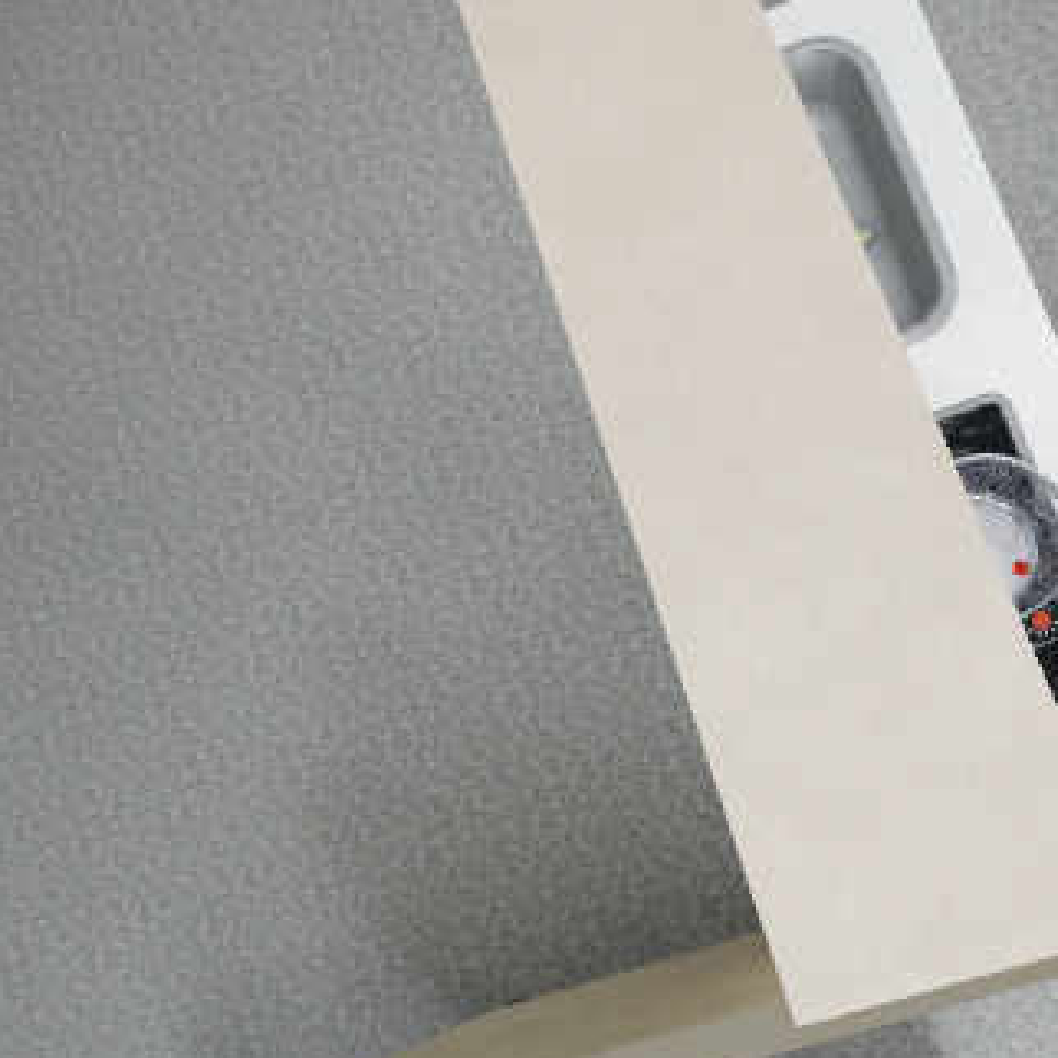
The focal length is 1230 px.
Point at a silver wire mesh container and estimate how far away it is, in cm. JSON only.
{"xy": [1010, 530], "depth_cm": 81.4}
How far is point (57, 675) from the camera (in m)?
1.74
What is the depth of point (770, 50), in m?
0.44
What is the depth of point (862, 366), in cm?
42.2
